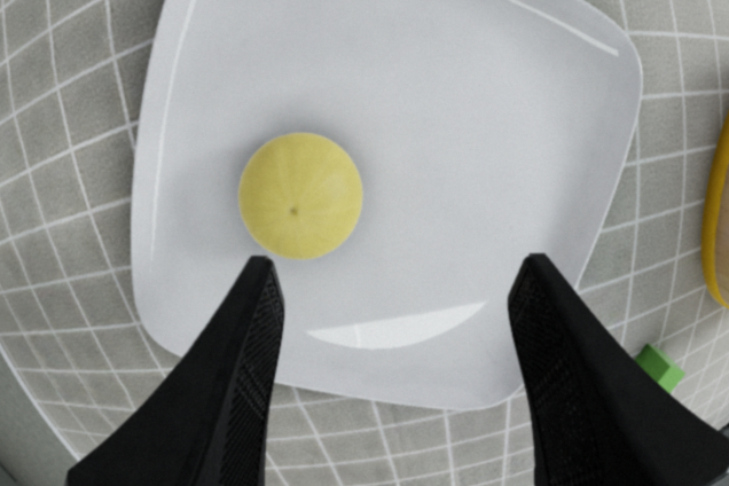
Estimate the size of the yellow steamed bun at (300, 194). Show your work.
Physical span: about 5.2 cm
Endpoints: (300, 133), (300, 259)
Apparent span = 259 - 133 = 126 px
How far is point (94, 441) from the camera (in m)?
0.250
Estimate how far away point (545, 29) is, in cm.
15.2
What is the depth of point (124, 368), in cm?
21.9
